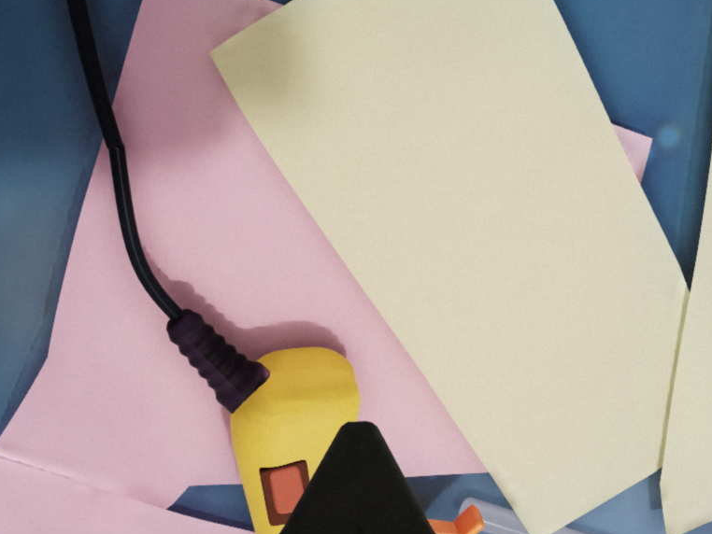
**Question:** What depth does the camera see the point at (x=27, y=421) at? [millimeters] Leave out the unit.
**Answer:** 201

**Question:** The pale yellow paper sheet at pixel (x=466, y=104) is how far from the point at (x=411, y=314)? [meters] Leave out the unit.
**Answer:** 0.049

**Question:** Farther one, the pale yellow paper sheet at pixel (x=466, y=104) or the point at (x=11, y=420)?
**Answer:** point at (x=11, y=420)

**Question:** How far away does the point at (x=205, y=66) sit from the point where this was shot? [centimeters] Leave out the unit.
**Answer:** 16.7

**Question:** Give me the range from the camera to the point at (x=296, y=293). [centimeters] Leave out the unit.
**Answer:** 19.2

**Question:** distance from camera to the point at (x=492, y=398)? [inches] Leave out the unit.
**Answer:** 8.1

